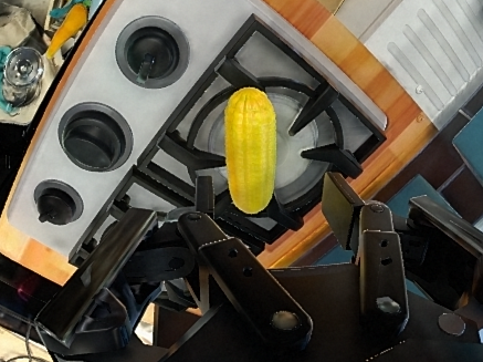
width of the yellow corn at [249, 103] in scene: 3.1 cm.
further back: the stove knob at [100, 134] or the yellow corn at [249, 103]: The stove knob.
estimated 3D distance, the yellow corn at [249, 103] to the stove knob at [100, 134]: 10.8 cm.
